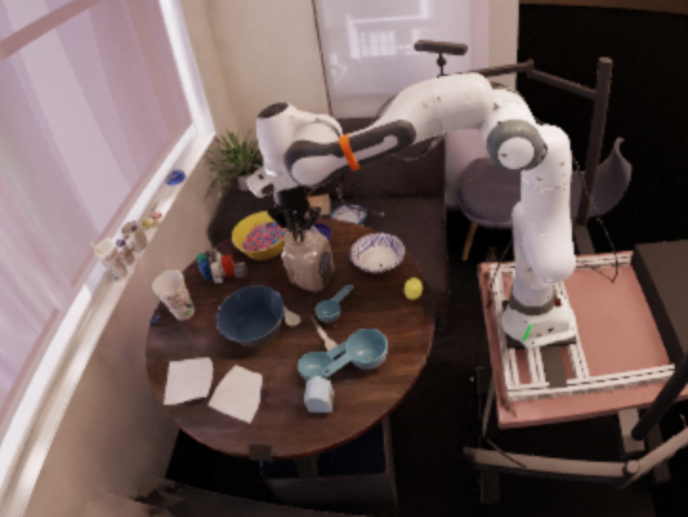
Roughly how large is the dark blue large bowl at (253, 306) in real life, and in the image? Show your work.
Real span ≈ 16.9 cm
Opposite edges: (216, 315), (283, 315)
Apparent span = 283 − 216 = 67 px
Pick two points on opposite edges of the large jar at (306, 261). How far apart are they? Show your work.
Real span ≈ 12.6 cm
Opposite edges: (285, 266), (332, 255)
Apparent span = √((332 − 285)² + (266 − 255)²) = 48 px
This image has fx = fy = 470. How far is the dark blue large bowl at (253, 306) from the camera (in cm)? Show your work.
Distance = focal length × real span / apparent span = 470 × 16.9 / 67 = 118.6 cm
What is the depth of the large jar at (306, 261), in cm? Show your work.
Distance = focal length × real span / apparent span = 470 × 12.6 / 48 = 123.4 cm
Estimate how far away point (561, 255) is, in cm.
95.6
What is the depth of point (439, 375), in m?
2.098
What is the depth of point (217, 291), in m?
1.239
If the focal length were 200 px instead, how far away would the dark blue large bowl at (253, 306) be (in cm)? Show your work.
Distance = focal length × real span / apparent span = 200 × 16.9 / 67 = 50.4 cm
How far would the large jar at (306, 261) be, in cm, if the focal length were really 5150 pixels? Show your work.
Distance = focal length × real span / apparent span = 5150 × 12.6 / 48 = 1351.9 cm
